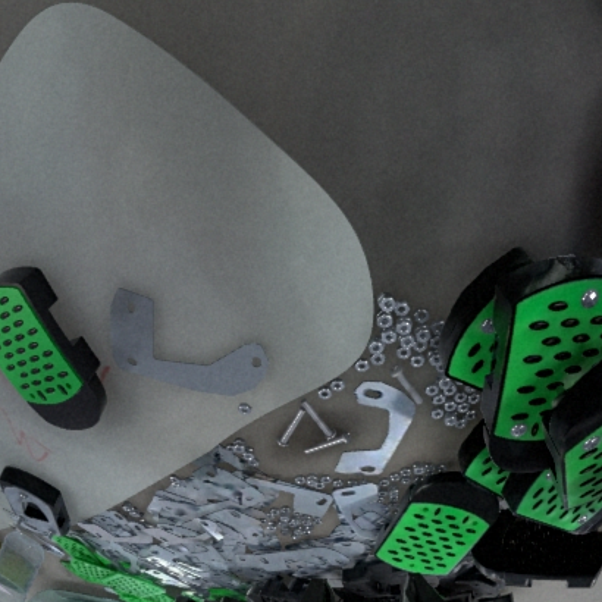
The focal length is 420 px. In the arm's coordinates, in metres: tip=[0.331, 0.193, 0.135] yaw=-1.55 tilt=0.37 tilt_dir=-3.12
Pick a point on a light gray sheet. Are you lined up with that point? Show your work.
Light gray sheet: pixel (46, 149)
Spot straight below the gripper: (356, 337)
Gap right in the image ≈ -0.145 m
Gap up in the image ≈ 0.102 m
Image right, in the arm's axes = (cos(yaw), sin(yaw)) = (cos(-1.55), sin(-1.55)) = (0.021, -1.000)
Image up, in the arm's axes = (-sin(yaw), cos(yaw)) = (1.000, 0.021)
Move = gap right · image right + gap up · image up = -0.145 · (0.021, -1.000) + 0.102 · (1.000, 0.021) = (0.099, 0.147) m
Target = tip + move = (0.331, 0.193) + (0.099, 0.147) = (0.430, 0.340) m
Length of the move = √(0.099² + 0.147²) = 0.177 m
Lined up (within 0.02 m)? 0.177 ≥ 0.02, so no
